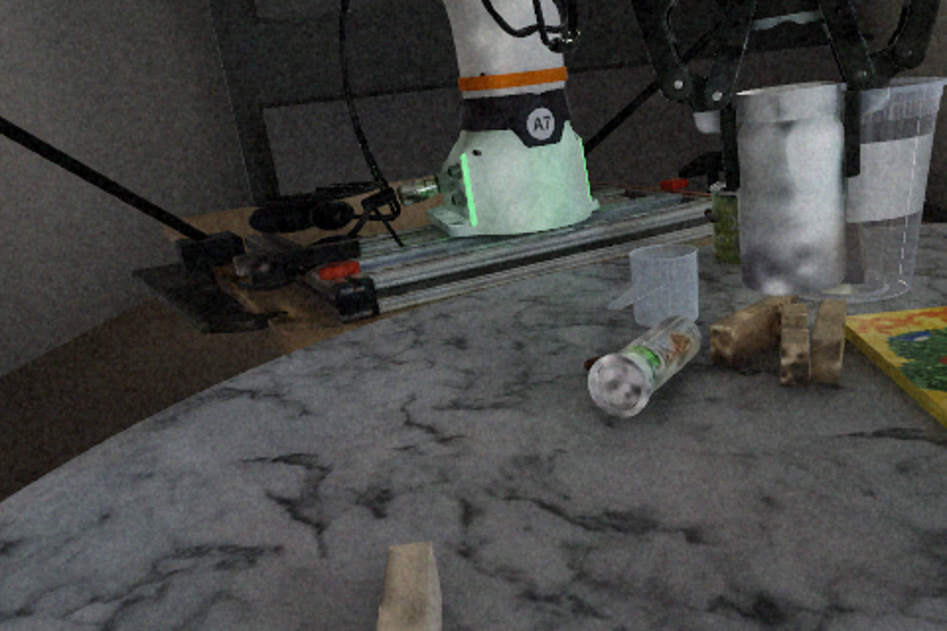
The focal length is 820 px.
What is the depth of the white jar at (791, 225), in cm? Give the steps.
Real span ≈ 8.1 cm
Edge pixels: (790, 120), (793, 295)
Apparent span = √((793 − 790)² + (295 − 120)²) = 175 px
Depth = focal length × real span ÷ apparent span = 820 × 8.1 ÷ 175 = 38.0 cm
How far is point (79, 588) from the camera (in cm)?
32.9
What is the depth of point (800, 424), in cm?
39.8
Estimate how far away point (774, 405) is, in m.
0.42
